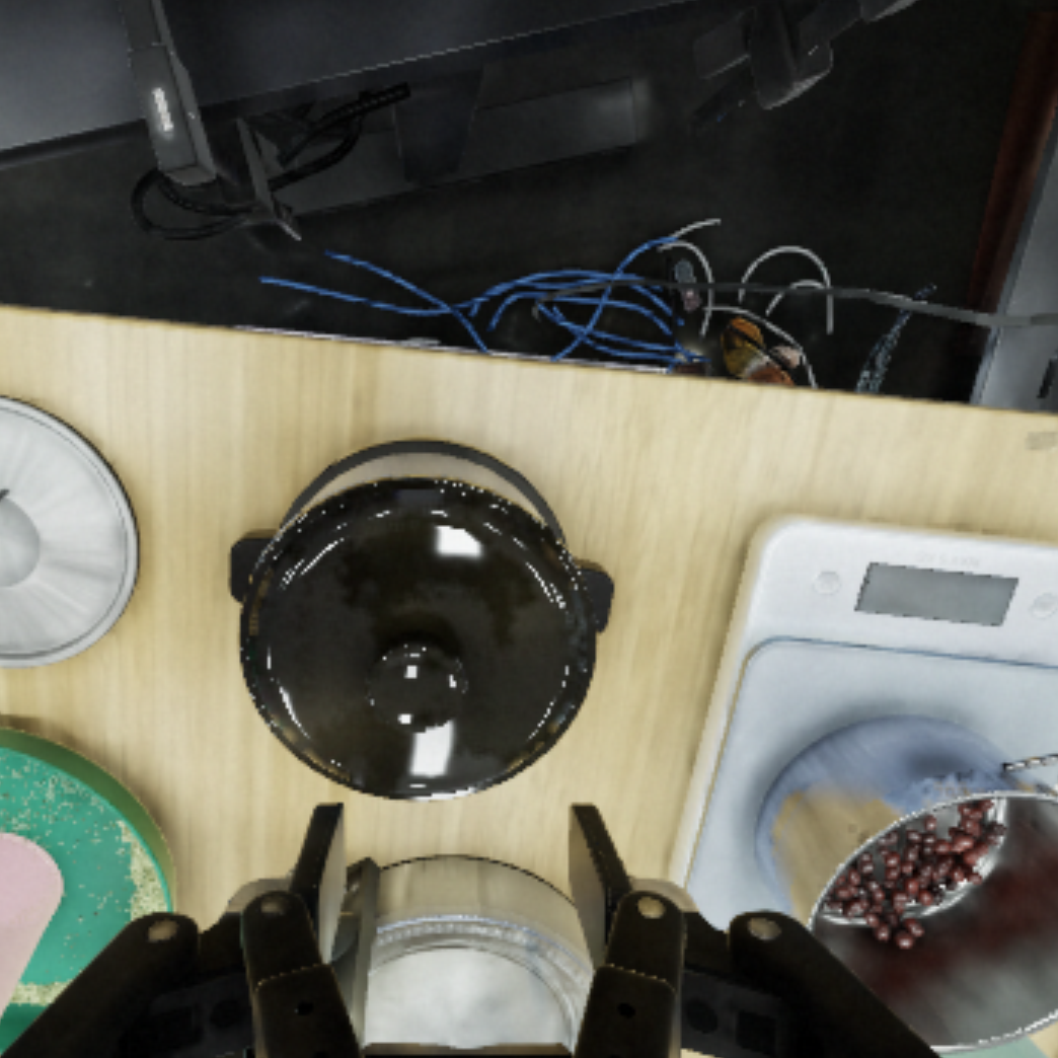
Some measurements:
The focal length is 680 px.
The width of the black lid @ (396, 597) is 12.2 centimeters.
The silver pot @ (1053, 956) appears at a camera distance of 26.8 centimeters.
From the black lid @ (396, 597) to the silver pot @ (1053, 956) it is 30.0 centimeters.
